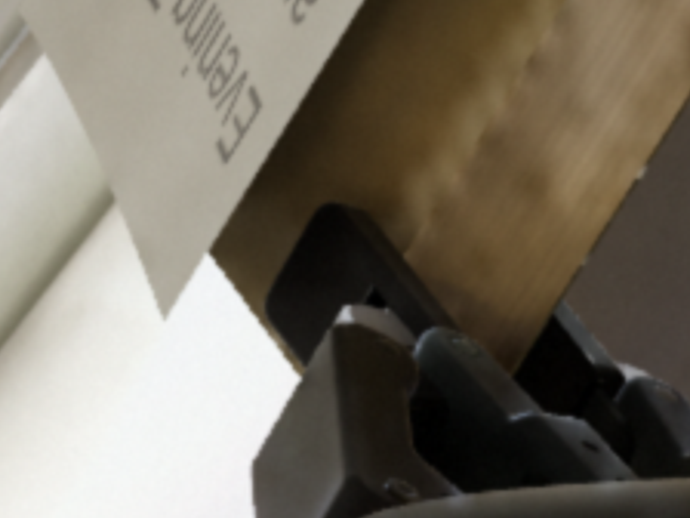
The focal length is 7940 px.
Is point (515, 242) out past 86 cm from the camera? Yes.
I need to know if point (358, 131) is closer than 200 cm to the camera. Yes.
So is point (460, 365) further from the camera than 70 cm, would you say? Yes.
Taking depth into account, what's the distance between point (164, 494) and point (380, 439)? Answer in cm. 49.6 cm.
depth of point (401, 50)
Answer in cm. 118.4 cm.
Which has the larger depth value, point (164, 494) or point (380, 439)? Point (164, 494).
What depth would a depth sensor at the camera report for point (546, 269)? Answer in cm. 117.6 cm.
